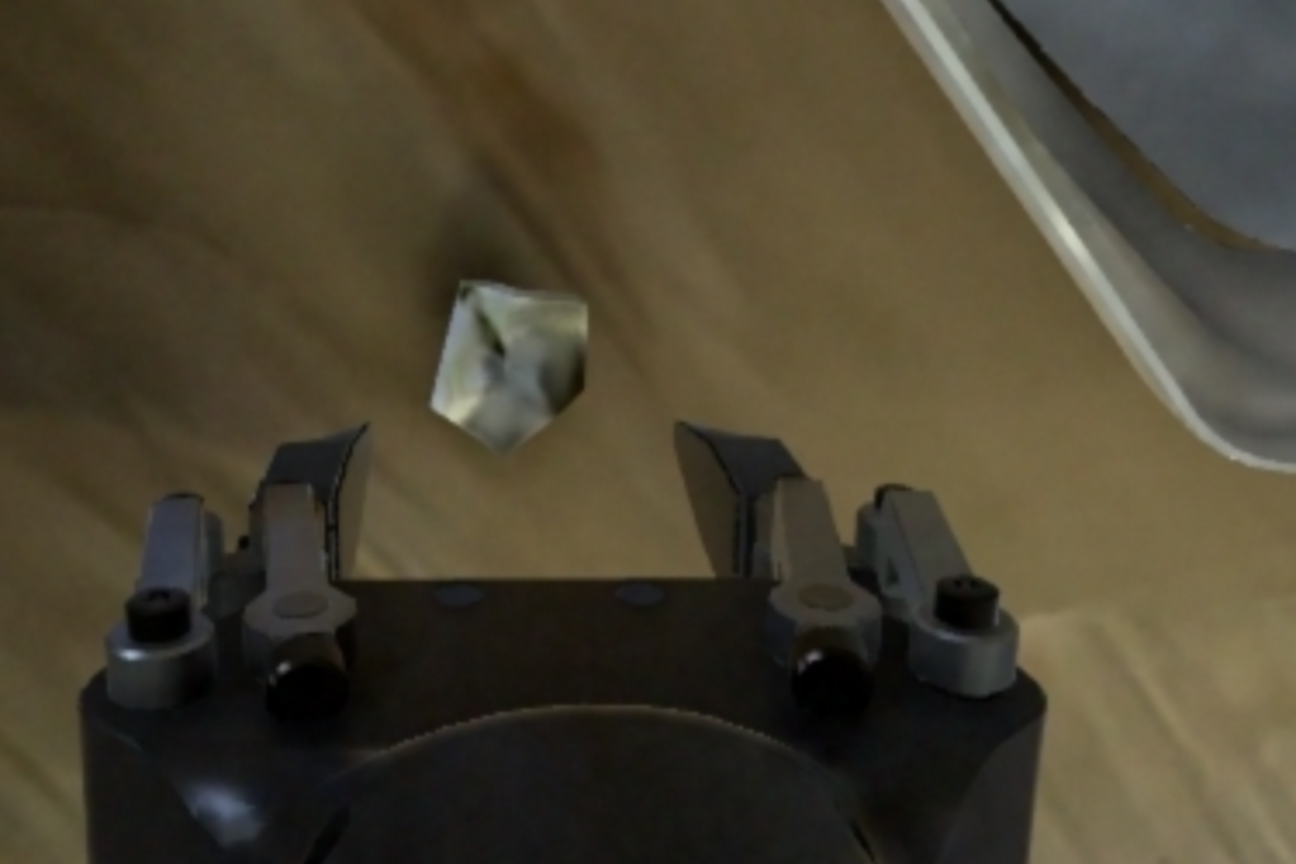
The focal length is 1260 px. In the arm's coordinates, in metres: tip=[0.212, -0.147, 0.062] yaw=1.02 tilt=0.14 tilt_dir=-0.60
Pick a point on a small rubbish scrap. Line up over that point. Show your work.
Small rubbish scrap: pixel (520, 364)
Where the gripper would land: (517, 345)
Gap right in the image ≈ 0.001 m
Gap up in the image ≈ -0.005 m
Image right, in the arm's axes = (cos(yaw), sin(yaw)) = (cos(1.02), sin(1.02)) = (0.523, 0.852)
Image up, in the arm's axes = (-sin(yaw), cos(yaw)) = (-0.852, 0.523)
Move = gap right × image right + gap up × image up = 0.001 × (0.523, 0.852) + (-0.005) × (-0.852, 0.523) = (0.005, -0.002) m
New position = tip + move = (0.212, -0.147) + (0.005, -0.002) = (0.217, -0.149) m
Distance to move = √(0.005² + (-0.002)²) = 0.005 m
Lined up before the move (within 0.02 m)? 0.005 < 0.02, so yes
